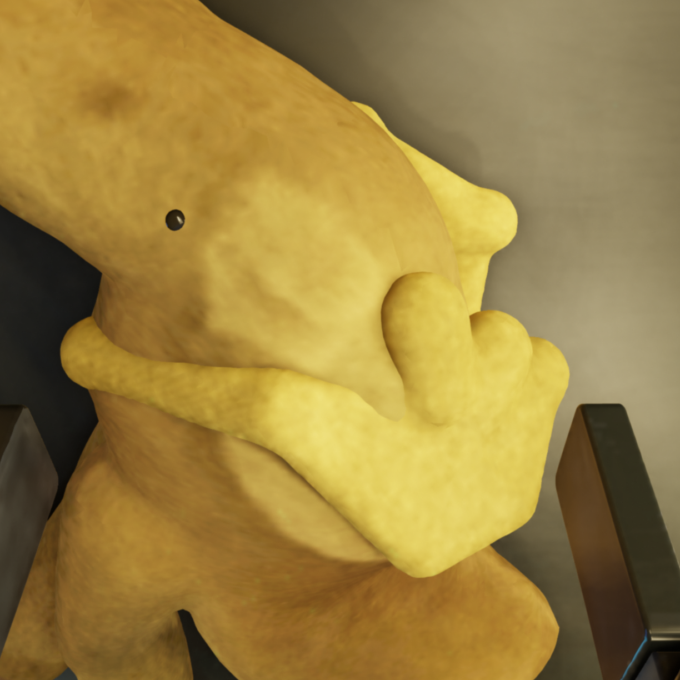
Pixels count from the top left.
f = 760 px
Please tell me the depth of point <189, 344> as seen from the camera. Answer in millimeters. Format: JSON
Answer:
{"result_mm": 100}
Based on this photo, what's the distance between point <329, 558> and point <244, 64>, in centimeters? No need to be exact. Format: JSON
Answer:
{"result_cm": 7}
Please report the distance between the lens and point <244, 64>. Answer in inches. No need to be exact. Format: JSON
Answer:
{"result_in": 4}
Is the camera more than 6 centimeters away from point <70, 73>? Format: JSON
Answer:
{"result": true}
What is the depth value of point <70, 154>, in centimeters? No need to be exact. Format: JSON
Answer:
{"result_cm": 10}
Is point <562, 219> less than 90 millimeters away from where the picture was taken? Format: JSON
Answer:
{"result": false}
